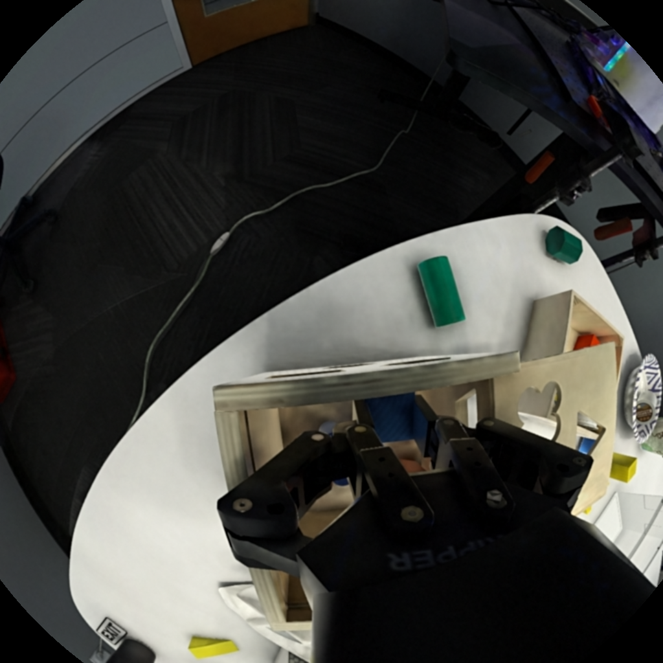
The camera sees the green cylinder at pixel 441,280 at a depth of 236 mm.
Of the chair at pixel 17,273 and the surface at 499,151, the one sitting further away is the surface at 499,151.
The picture puts the surface at 271,612 at a depth of 90 mm.
Between the surface at 238,587 and the surface at 267,167, the lens is nearest to the surface at 238,587.
The distance between the lens and the surface at 181,309 is 915 mm.
